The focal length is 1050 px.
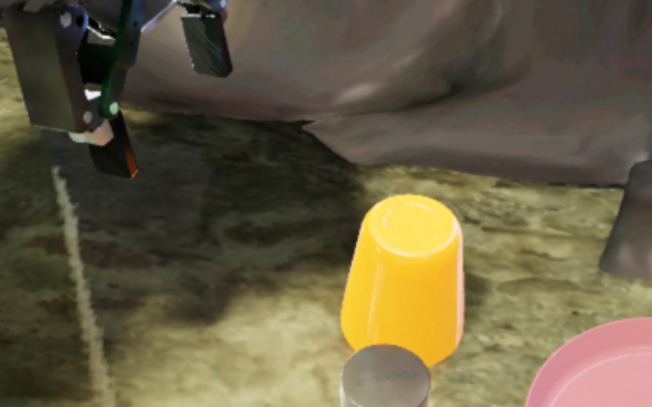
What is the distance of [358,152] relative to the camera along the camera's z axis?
2.486 feet

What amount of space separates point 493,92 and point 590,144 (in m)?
0.097

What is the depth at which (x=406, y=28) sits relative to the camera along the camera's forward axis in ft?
2.496

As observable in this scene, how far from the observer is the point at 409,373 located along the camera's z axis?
0.513 m

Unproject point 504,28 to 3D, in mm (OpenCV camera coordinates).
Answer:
(136, -134, 794)

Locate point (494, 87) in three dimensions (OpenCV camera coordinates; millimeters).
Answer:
(129, -89, 798)

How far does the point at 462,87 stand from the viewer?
80.3 cm

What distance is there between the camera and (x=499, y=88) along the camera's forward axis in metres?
0.797

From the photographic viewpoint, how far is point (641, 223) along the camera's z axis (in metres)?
0.706

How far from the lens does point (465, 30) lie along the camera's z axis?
776 mm

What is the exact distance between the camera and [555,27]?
771 mm
